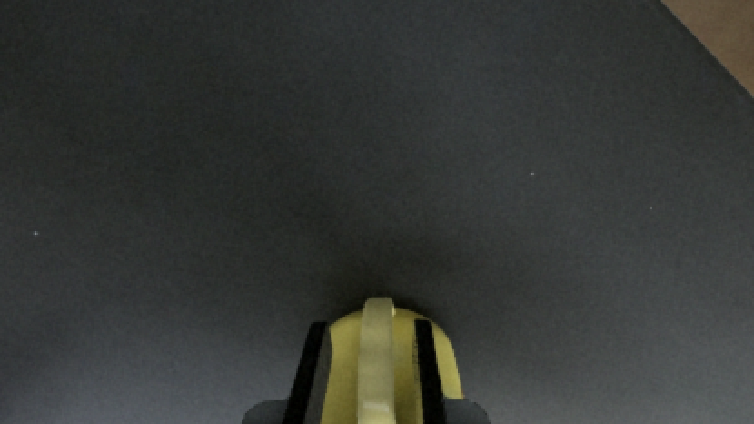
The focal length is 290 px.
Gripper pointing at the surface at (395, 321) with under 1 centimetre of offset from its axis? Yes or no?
No
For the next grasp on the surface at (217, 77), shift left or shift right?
Left
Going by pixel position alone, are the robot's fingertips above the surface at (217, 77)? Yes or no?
No
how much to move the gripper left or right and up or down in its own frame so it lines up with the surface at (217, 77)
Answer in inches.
Left 2.2 inches, up 3.5 inches
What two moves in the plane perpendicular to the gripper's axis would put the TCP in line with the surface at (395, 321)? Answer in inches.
Right 0.4 inches, down 1.2 inches
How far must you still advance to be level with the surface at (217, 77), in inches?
1.6 inches
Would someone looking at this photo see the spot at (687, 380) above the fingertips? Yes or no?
No
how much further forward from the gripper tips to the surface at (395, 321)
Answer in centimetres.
3.0 centimetres
